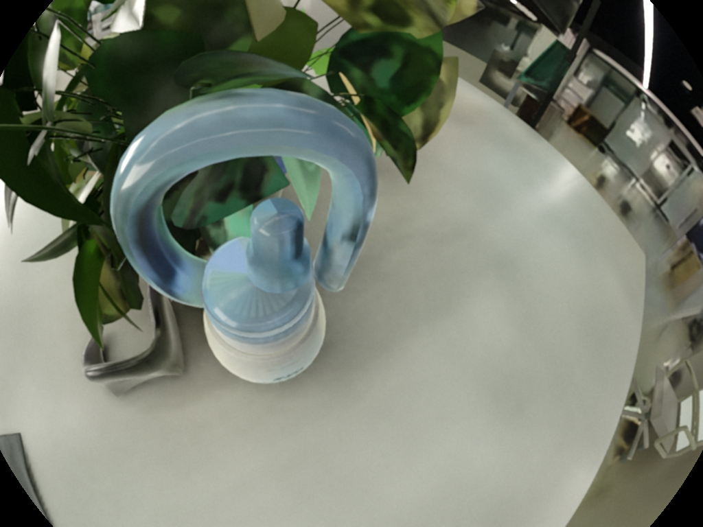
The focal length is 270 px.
quick check: the spot at (435, 433) or the spot at (220, 261) closer to cam? -> the spot at (220, 261)
Report the point-to-point distance between the spot at (424, 132) and the spot at (386, 60). -> 9.1 cm
Depth to the spot at (301, 399), please. -> 21.5 cm
How much distance separates the camera from the spot at (459, 439)? -> 21.7 cm
